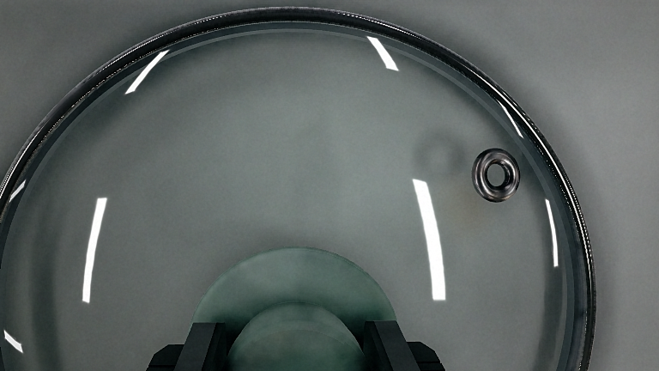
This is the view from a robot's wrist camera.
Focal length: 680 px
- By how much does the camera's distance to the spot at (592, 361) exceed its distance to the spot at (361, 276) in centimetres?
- 3.9 cm
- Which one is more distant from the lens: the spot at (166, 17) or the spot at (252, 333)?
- the spot at (166, 17)
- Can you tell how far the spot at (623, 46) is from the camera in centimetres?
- 17.9 cm
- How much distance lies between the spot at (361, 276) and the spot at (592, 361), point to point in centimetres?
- 8.3 cm
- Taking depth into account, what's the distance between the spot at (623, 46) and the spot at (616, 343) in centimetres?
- 8.3 cm
